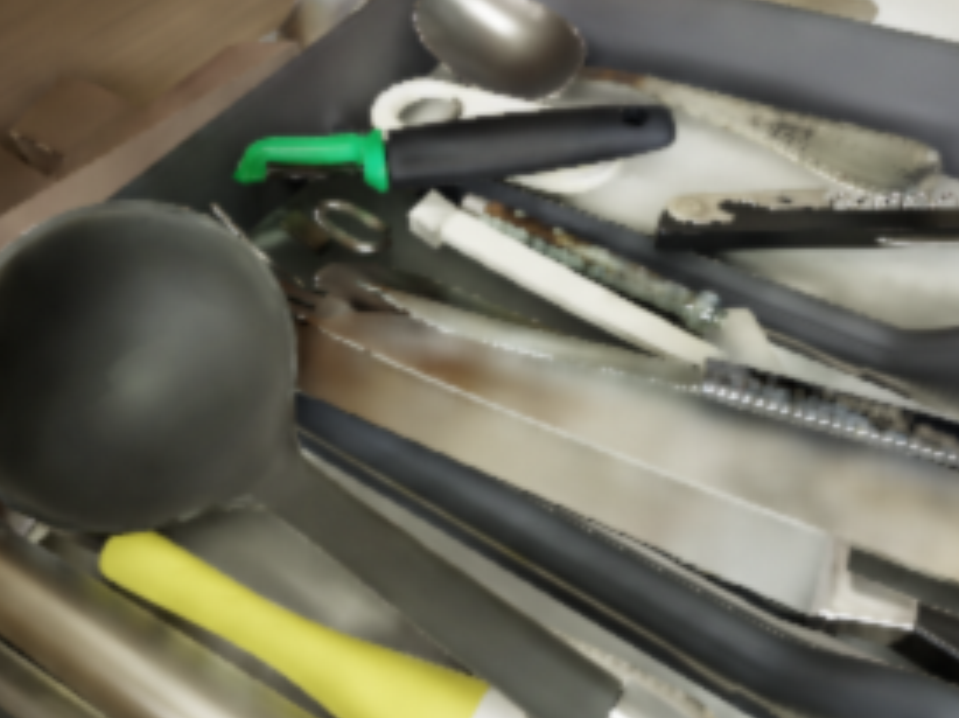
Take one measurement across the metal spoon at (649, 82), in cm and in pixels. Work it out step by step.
Actual size ≈ 22.2 cm
Endpoints: (413, 19), (941, 160)
Size in the image = √((941 − 413)² + (160 − 19)²) = 547 px
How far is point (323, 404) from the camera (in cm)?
21.9
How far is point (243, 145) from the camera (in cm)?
27.2
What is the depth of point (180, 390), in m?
0.216
